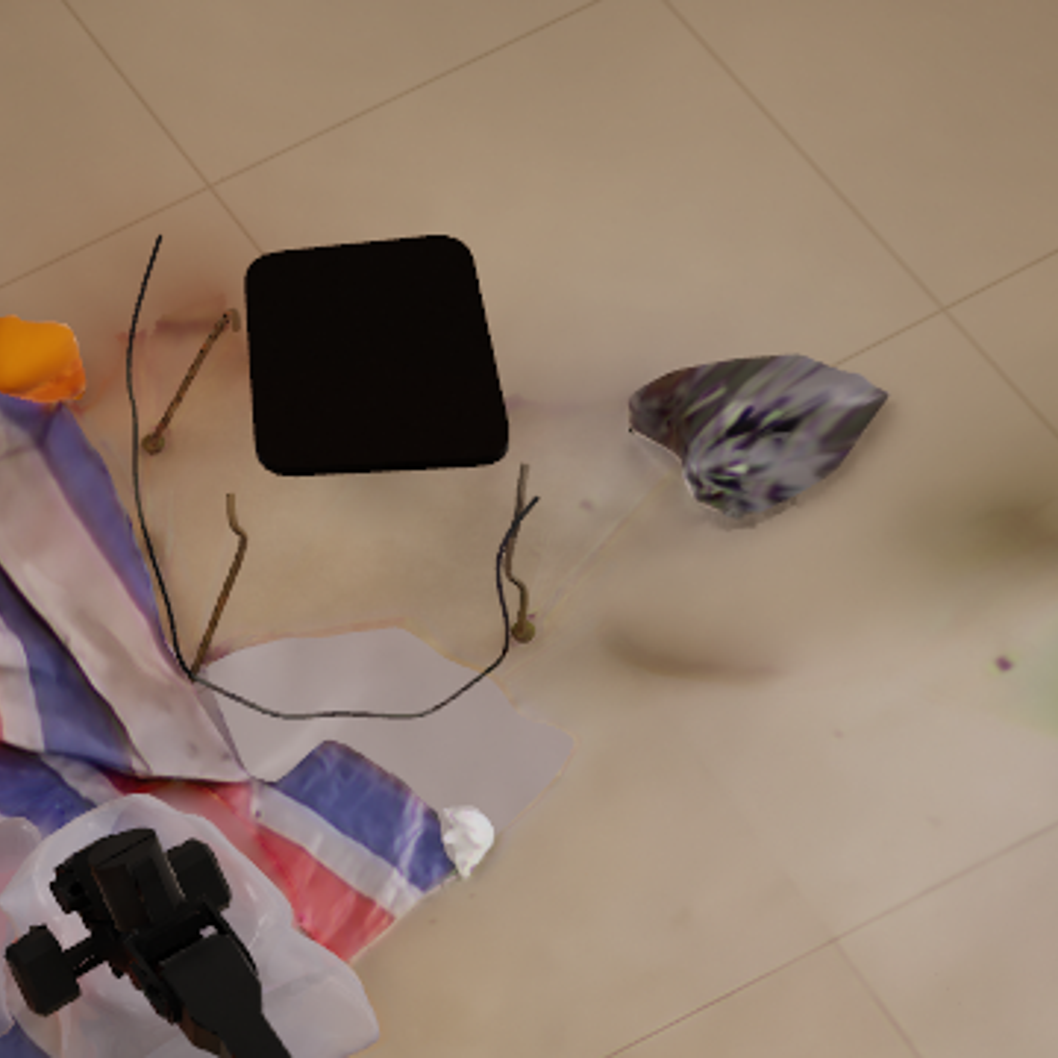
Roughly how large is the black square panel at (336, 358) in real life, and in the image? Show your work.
True size ~ 24.6 cm
Endpoints: (250, 364), (493, 348)
Size in the image = sqrt((493 - 250)**2 + (364 - 348)**2) = 244 px
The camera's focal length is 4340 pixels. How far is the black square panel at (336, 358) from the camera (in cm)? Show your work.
Distance = focal length * true size / size in the image = 4340 * 24.6 / 244 = 437.6 cm
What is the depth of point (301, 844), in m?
4.36
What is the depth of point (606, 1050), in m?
4.21
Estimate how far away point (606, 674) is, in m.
4.47
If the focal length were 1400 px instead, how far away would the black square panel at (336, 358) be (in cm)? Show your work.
Distance = focal length * true size / size in the image = 1400 * 24.6 / 244 = 141.1 cm
